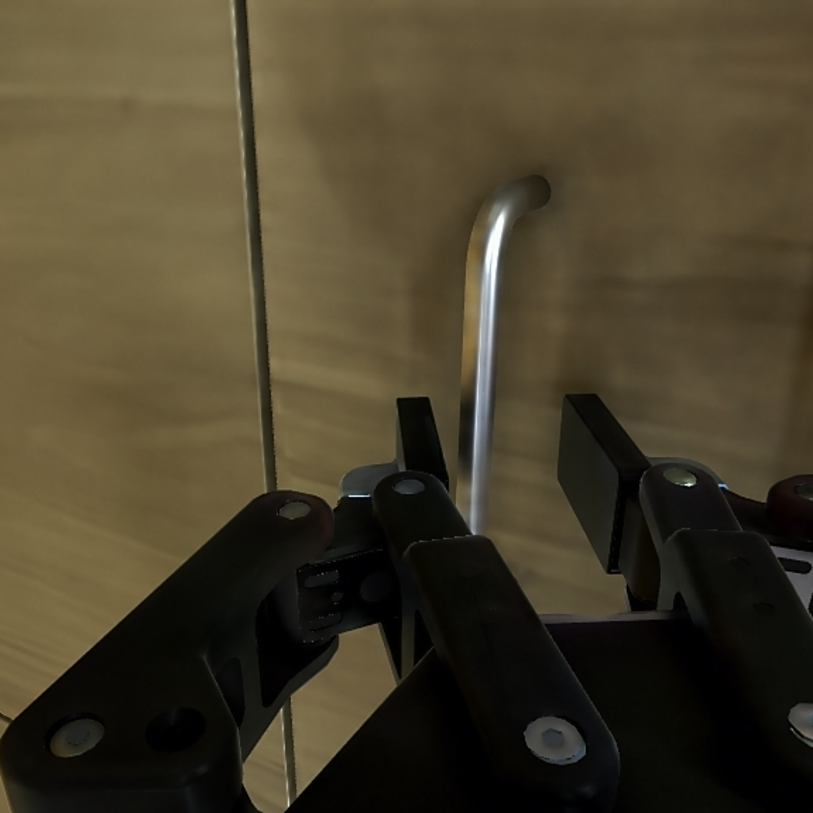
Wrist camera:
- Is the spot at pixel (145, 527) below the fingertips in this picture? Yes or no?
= yes
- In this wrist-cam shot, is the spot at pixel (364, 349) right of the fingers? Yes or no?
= no
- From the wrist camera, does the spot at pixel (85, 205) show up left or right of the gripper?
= left
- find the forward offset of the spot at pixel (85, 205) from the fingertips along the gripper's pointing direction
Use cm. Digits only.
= 9.5
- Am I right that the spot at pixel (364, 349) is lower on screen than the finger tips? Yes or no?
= no
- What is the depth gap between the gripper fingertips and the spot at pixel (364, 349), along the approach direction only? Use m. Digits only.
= 0.042
